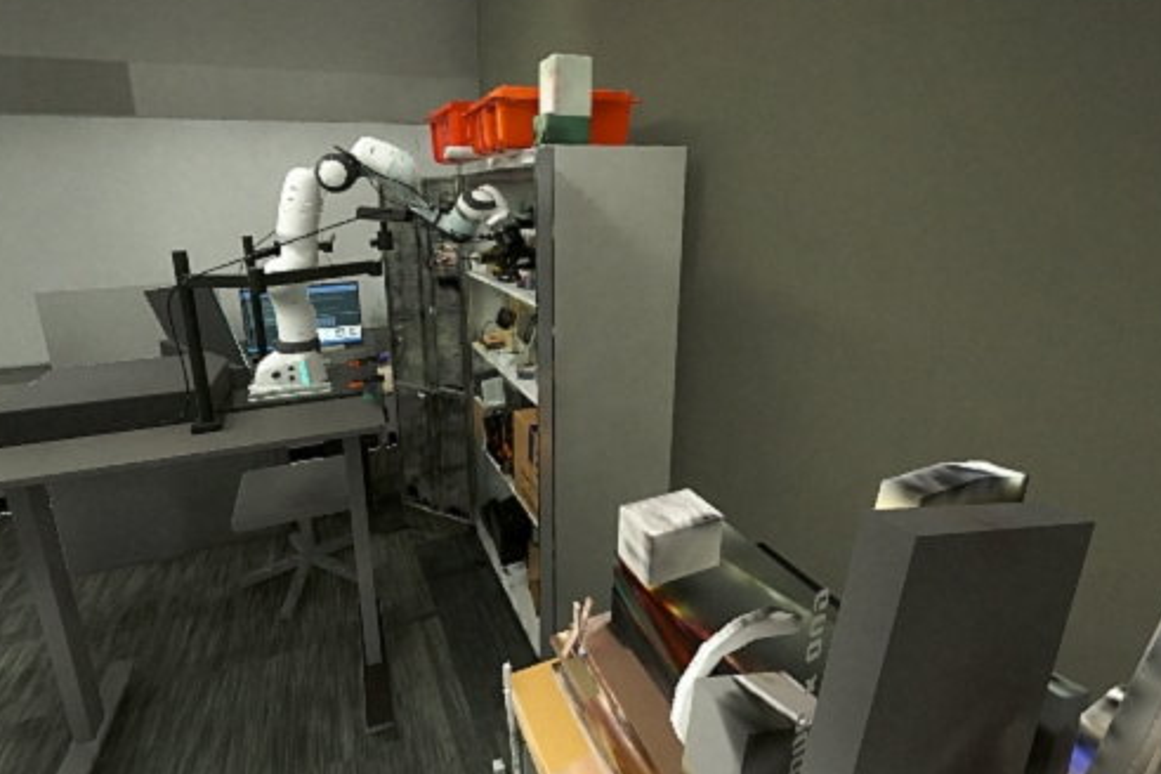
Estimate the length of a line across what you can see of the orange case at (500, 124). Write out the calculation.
Physical span ≈ 19.0 cm
Edge pixels: (500, 87), (500, 155)
Span in the image = 155 − 87 = 68 px
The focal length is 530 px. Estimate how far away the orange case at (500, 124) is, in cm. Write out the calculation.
Depth = focal length × physical span / span in the image = 530 × 19.0 / 68 = 148.1 cm
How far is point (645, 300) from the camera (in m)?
1.54
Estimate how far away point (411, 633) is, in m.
2.11
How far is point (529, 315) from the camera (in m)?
2.10
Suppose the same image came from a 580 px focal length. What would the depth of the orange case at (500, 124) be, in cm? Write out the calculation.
Depth = focal length × physical span / span in the image = 580 × 19.0 / 68 = 162.1 cm
